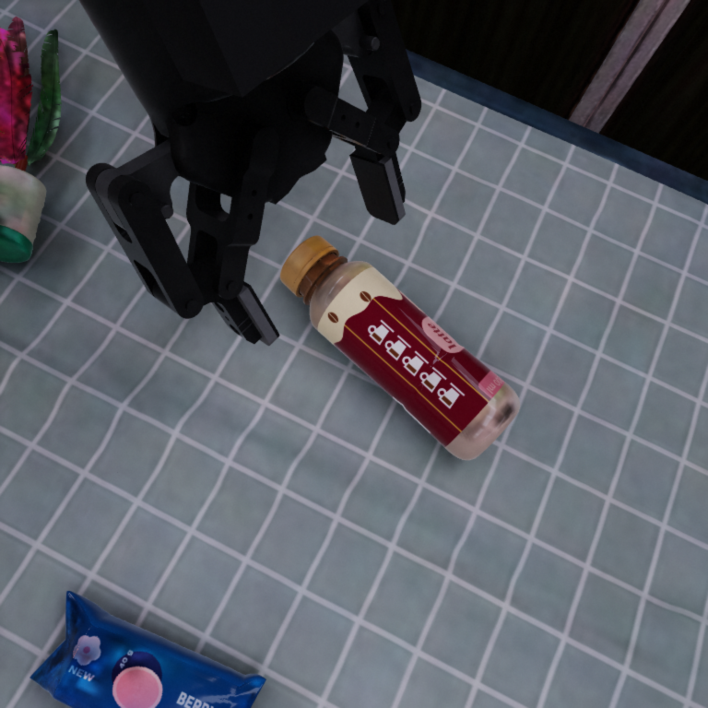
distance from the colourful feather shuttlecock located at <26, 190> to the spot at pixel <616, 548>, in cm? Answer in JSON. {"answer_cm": 45.0}
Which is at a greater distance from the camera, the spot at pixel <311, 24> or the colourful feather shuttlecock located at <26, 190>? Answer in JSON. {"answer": "colourful feather shuttlecock located at <26, 190>"}
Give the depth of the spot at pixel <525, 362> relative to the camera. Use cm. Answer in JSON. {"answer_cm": 40.6}
